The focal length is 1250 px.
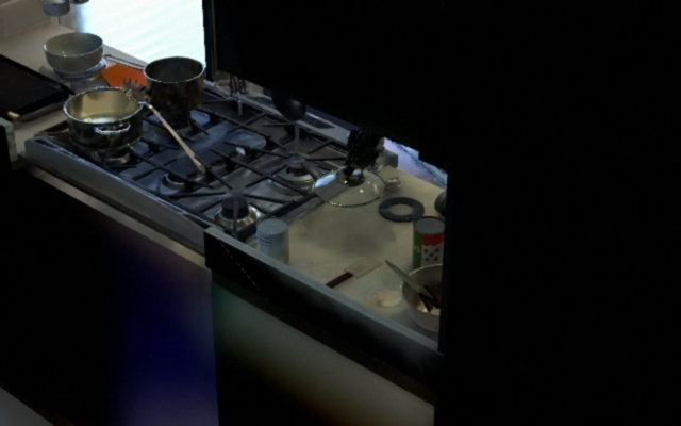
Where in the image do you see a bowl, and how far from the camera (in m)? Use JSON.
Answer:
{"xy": [66, 49], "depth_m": 3.794}

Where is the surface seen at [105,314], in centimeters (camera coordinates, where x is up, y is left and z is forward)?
(-27.5, 63.6, 337.4)

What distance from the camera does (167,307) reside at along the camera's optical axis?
123.79 inches

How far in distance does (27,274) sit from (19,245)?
0.303ft

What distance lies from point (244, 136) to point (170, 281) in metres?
0.595

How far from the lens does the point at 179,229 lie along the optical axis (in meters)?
2.991

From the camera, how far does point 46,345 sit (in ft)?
12.134

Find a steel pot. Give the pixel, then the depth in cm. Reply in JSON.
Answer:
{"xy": [117, 128], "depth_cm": 325.2}

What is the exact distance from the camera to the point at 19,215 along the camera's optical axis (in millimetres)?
3440

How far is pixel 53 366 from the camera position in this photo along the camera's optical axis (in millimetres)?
3715

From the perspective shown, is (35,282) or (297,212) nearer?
(297,212)

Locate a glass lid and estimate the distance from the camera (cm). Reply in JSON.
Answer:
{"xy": [333, 189], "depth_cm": 299.2}

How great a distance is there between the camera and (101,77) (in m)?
3.752

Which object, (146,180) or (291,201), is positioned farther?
(146,180)

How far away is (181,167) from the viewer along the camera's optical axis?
10.834ft

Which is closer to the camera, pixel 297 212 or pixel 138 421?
pixel 297 212

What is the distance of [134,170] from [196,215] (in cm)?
40.7

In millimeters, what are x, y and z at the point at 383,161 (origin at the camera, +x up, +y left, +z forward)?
(138, -115, 3318)

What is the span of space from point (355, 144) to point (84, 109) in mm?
855

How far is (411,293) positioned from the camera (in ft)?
9.056
